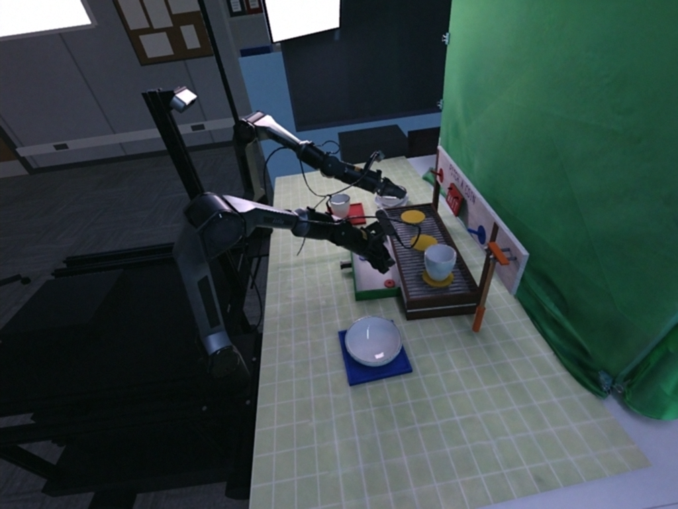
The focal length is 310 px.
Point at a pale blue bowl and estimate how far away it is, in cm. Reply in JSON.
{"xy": [381, 337], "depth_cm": 74.1}
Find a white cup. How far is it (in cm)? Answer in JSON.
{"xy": [439, 269], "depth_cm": 73.7}
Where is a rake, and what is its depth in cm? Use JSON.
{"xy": [475, 329], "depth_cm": 70.6}
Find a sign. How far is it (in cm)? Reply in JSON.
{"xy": [457, 205], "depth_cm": 79.1}
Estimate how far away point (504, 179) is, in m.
0.83
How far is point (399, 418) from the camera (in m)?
0.61
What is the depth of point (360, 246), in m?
0.71
